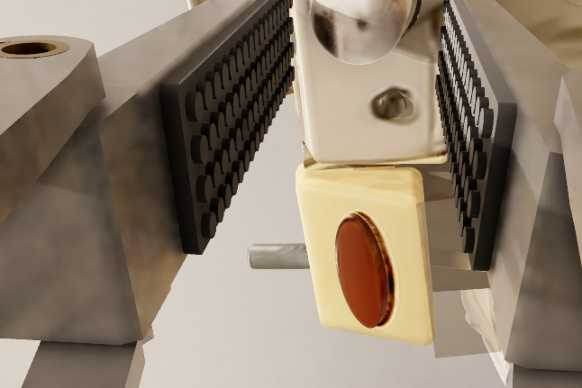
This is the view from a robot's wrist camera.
Measured against the claw, the spot at (320, 308) lies left.
